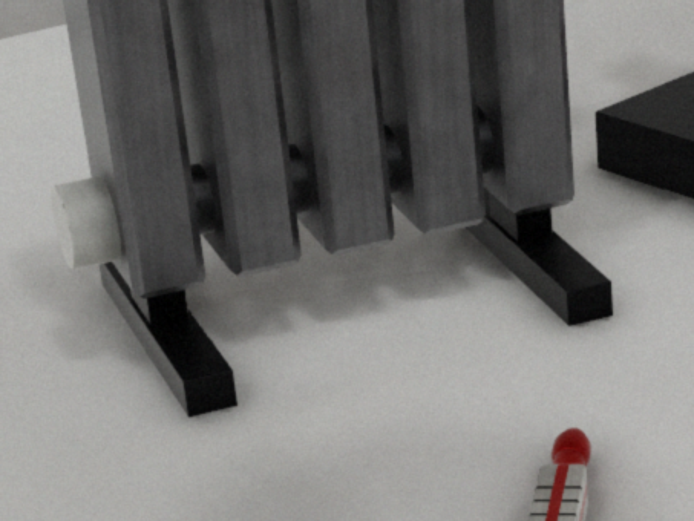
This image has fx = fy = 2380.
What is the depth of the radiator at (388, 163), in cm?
48.2
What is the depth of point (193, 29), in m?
0.452
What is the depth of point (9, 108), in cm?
62.0
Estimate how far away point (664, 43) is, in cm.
62.9
